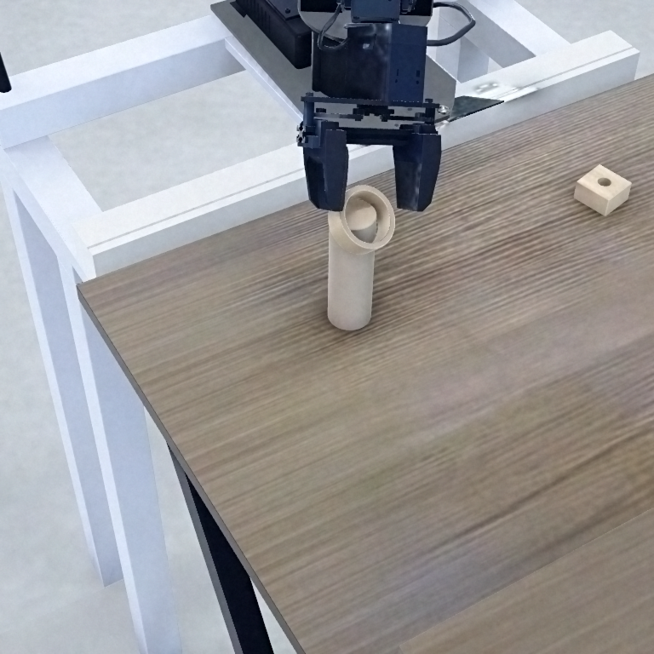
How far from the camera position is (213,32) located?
108.1 centimetres

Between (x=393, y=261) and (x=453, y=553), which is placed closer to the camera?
(x=453, y=553)

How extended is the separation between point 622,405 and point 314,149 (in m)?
0.253

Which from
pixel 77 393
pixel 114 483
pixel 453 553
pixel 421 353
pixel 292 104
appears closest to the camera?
pixel 453 553

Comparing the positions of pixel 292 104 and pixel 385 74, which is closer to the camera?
pixel 385 74

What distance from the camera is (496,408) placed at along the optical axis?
2.555 feet

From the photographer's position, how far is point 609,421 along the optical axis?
77.2 centimetres

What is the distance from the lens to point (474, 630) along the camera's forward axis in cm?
52.0

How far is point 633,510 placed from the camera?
0.725 m

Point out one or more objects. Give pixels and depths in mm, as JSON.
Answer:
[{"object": "wooden ring", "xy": [343, 236], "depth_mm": 752}, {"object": "small wooden block", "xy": [610, 186], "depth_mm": 907}]

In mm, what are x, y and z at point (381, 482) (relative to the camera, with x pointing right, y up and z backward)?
(32, -93, -738)

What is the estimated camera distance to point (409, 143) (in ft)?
2.542

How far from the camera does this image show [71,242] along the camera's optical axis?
37.39 inches

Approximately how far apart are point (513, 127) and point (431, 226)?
0.458 feet

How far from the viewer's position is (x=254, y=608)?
2.683 feet

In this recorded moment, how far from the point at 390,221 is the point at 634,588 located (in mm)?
309

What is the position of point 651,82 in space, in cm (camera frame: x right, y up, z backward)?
(27.0, 20.4, -102.7)

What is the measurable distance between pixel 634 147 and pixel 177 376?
41.6 cm
